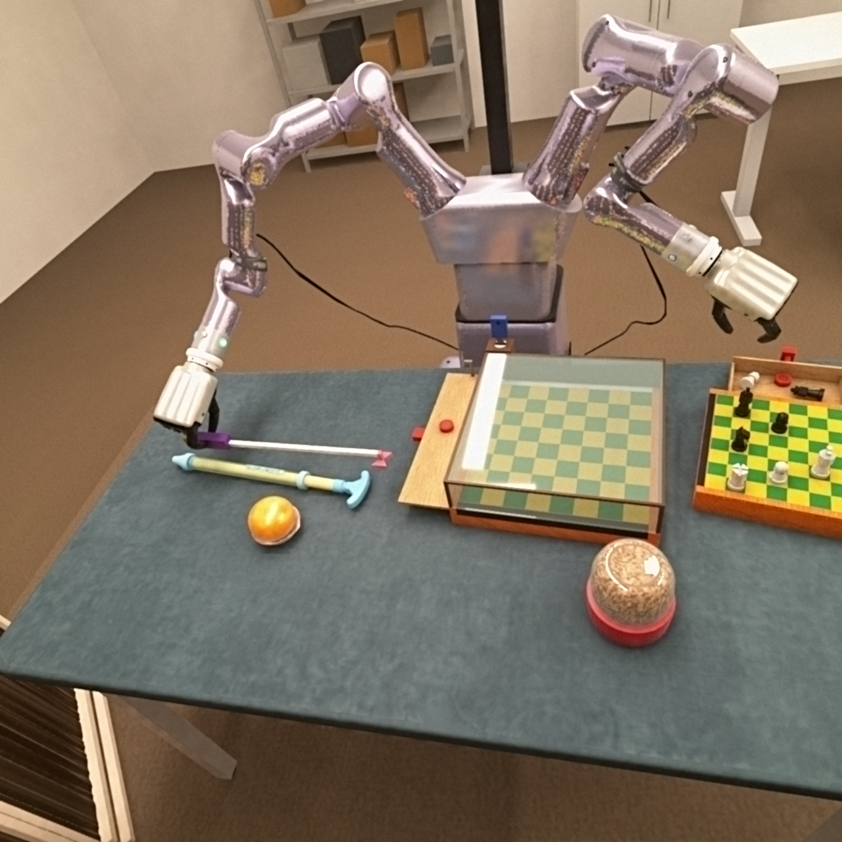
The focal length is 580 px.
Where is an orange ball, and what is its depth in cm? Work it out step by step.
Pixel: (275, 521)
Edges: (254, 536), (288, 501)
Span in the image = sqrt((288 - 254)^2 + (536 - 501)^2) = 49 px
Physical span ≈ 7.5 cm
Distance = focal length * physical span / span in the image = 580 * 7.5 / 49 = 88.8 cm
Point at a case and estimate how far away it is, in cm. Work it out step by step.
Pixel: (531, 435)
Edges: (427, 424), (664, 454)
Span in the image = sqrt((664 - 427)^2 + (454 - 424)^2) = 239 px
Physical span ≈ 40.2 cm
Distance = focal length * physical span / span in the image = 580 * 40.2 / 239 = 97.6 cm
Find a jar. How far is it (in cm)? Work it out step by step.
Pixel: (646, 593)
Edges: (630, 538), (630, 645)
Span in the image = 645 - 538 = 107 px
Physical span ≈ 13.7 cm
Distance = focal length * physical span / span in the image = 580 * 13.7 / 107 = 74.3 cm
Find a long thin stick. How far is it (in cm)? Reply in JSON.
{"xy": [214, 438], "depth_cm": 106.4}
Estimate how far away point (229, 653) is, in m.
0.84
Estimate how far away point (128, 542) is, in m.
1.03
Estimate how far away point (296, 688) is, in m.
0.79
